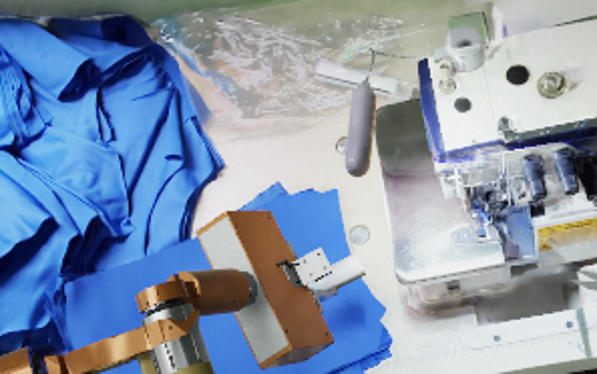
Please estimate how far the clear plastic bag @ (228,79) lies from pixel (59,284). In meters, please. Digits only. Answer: 0.35
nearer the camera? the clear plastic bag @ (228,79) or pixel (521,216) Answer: pixel (521,216)
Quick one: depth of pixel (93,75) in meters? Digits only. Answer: 1.82
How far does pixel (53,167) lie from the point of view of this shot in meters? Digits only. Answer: 1.77
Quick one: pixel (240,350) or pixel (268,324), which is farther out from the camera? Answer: pixel (240,350)
